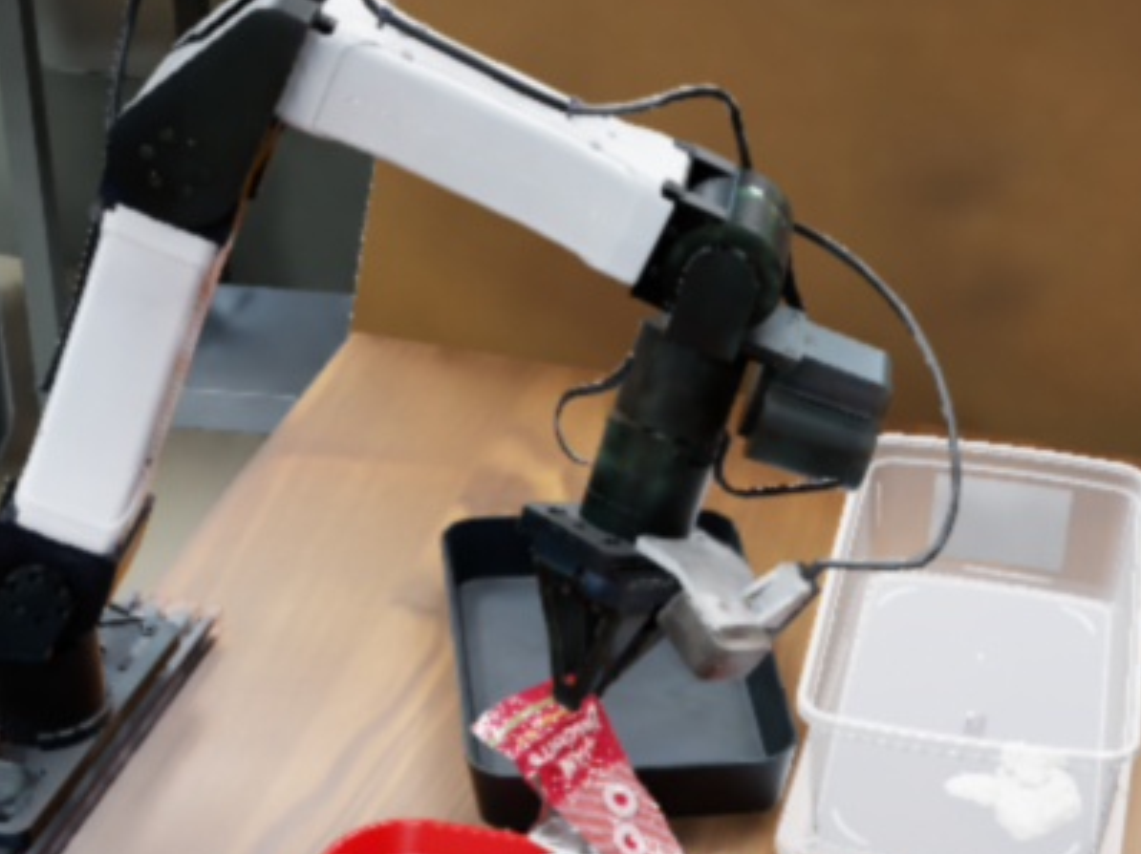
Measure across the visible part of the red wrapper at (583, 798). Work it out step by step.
Actual size ≈ 6.1 cm
Edge pixels: (530, 829), (632, 770)
Apparent size = √((632 - 530)² + (829 - 770)²) = 118 px
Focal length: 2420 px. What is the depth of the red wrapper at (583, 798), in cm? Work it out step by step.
Depth = focal length × actual size / apparent size = 2420 × 6.1 / 118 = 125.1 cm
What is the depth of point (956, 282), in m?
1.715
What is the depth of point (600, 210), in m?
1.121
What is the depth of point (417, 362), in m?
1.785
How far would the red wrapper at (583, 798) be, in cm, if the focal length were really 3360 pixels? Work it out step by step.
Depth = focal length × actual size / apparent size = 3360 × 6.1 / 118 = 173.7 cm
